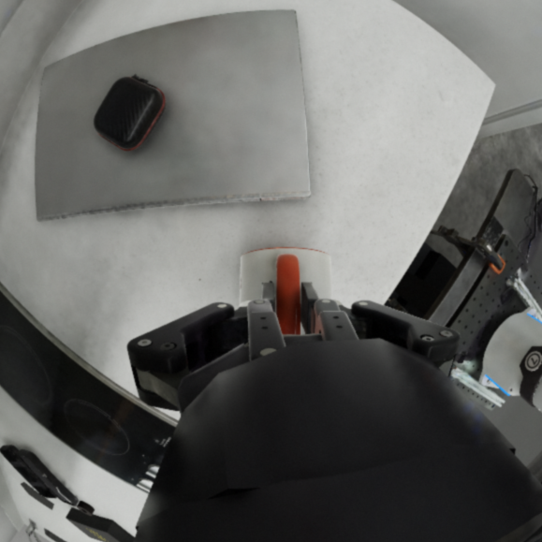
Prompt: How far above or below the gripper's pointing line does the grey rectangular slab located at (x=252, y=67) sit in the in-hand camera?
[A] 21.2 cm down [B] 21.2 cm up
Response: B

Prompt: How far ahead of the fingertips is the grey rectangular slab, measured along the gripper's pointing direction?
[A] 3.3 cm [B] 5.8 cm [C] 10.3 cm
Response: C

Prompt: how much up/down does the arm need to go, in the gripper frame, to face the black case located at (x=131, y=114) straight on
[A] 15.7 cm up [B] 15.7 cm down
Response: A

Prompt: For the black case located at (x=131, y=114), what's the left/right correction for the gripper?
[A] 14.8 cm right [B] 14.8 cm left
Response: B

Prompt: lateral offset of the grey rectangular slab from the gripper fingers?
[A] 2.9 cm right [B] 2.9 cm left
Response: B

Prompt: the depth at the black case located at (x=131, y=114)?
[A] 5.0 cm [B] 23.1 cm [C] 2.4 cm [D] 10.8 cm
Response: B

